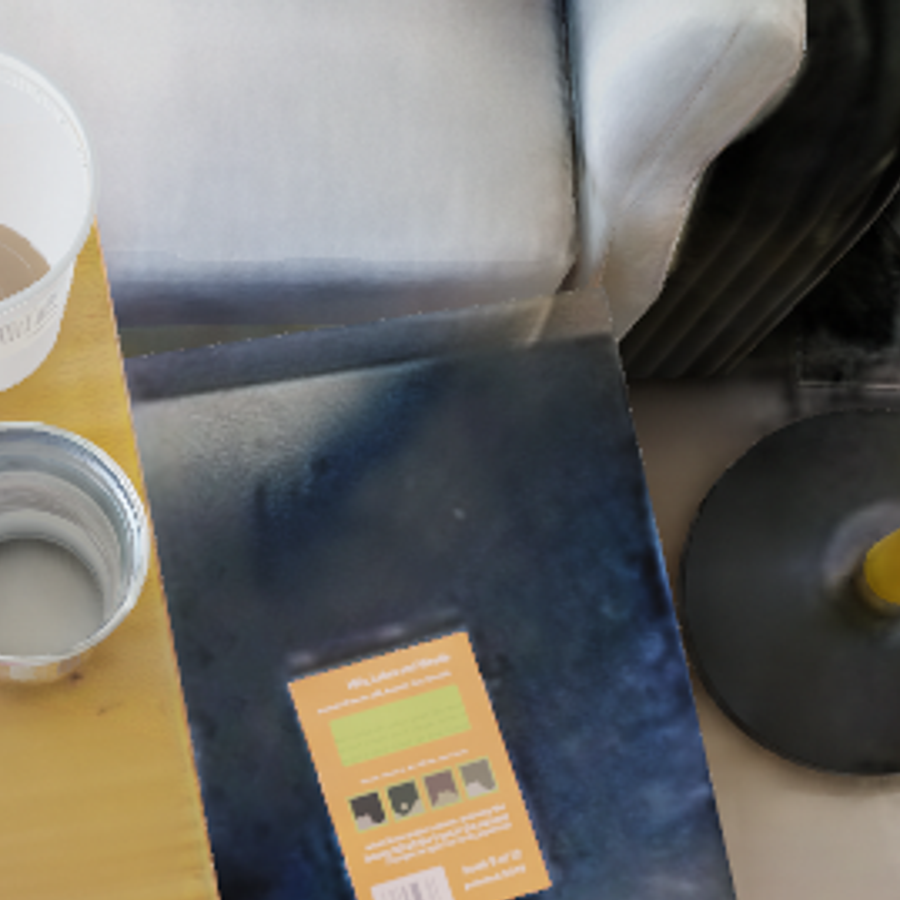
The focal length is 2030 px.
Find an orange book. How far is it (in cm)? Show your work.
Location: (413, 791)
Opposite edges: (331, 813), (508, 756)
Apparent size = √((508 - 331)² + (813 - 756)²) = 186 px
Real size ≈ 13.3 cm
Distance from the camera = focal length × real size / apparent size = 2030 × 13.3 / 186 = 145.2 cm
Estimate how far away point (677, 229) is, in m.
1.564
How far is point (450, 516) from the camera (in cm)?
147.9
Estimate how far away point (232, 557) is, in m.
1.466
